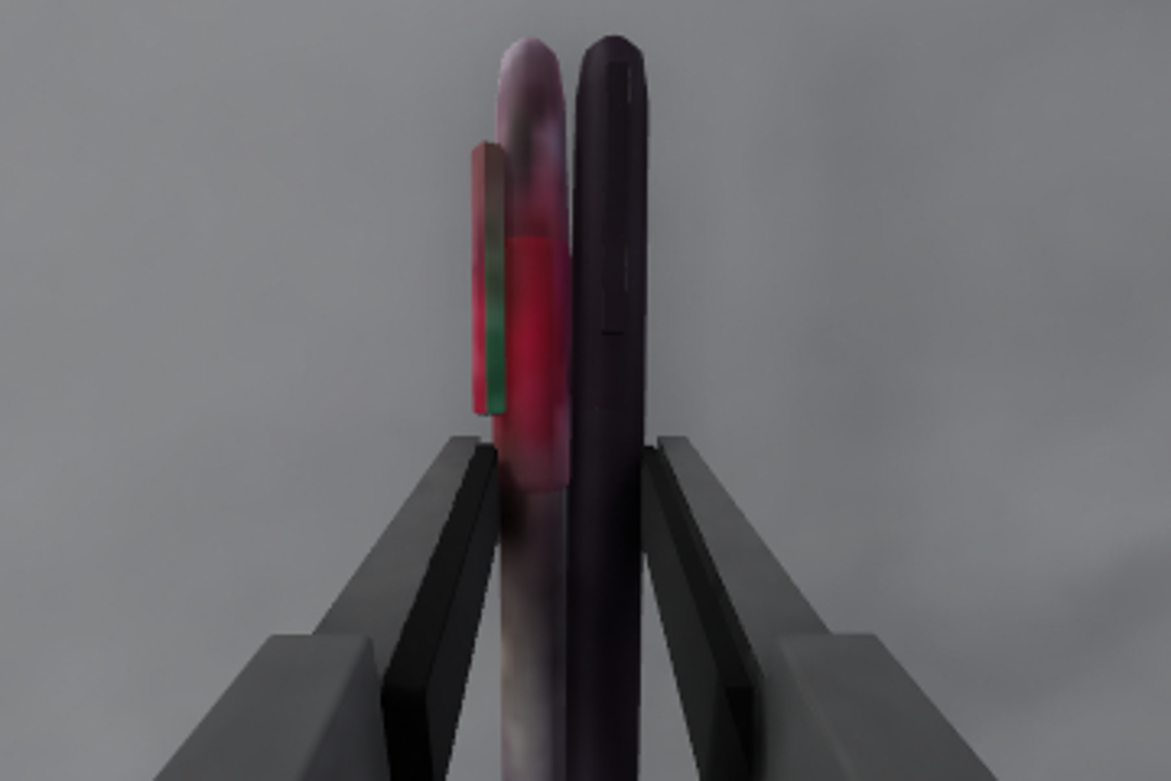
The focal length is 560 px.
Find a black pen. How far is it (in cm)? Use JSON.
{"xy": [600, 600], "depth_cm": 7.5}
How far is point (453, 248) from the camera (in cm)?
12.6
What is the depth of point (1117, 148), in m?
0.128
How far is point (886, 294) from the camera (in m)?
0.130
